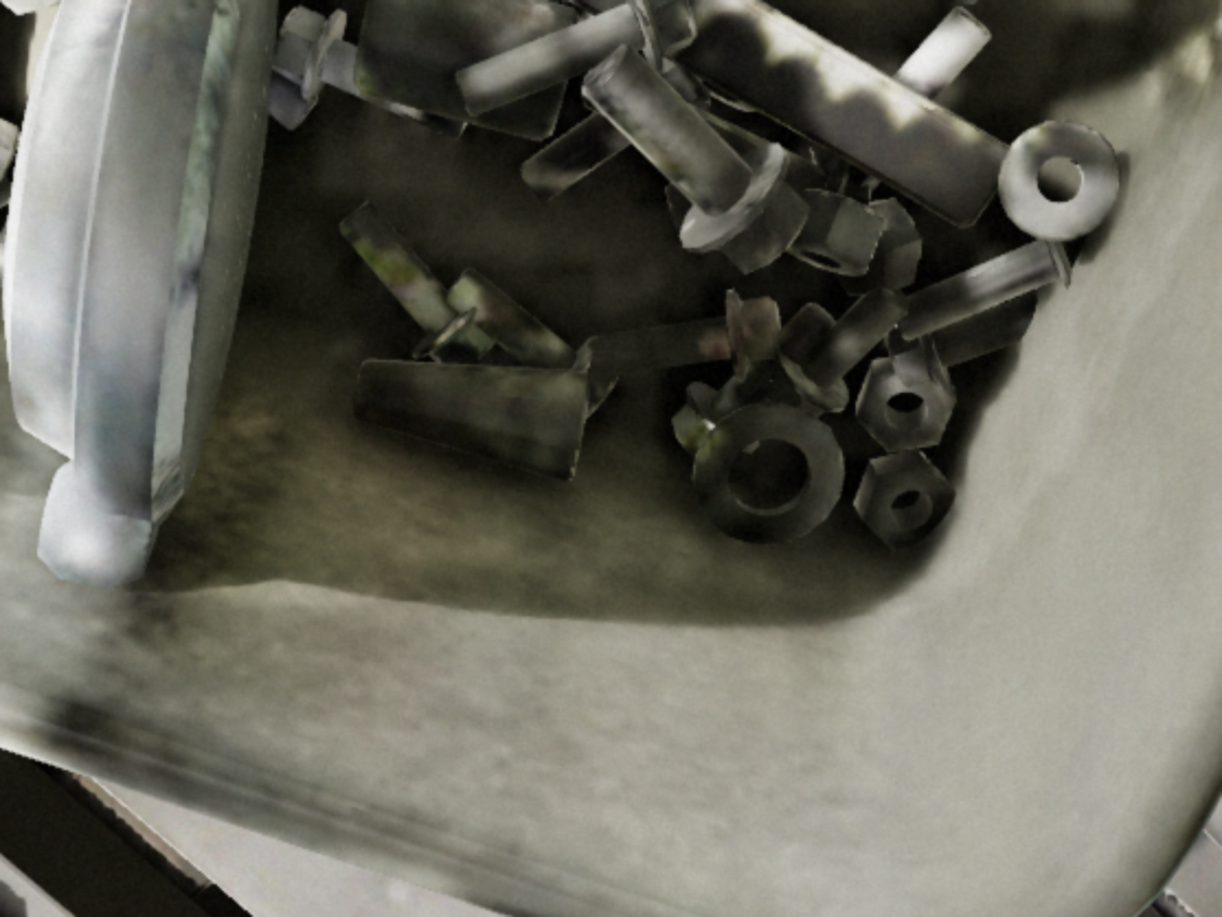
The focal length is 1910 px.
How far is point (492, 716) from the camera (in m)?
0.156
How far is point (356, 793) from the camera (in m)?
0.145
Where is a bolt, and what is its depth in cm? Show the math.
Position in the image: (626, 88)
Opposite edges: (631, 43), (774, 258)
Size in pixels = sqrt((774 - 631)^2 + (258 - 43)^2) = 258 px
Physical size: about 2.2 cm
Depth = focal length * physical size / size in pixels = 1910 * 2.2 / 258 = 16.3 cm
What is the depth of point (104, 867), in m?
0.237
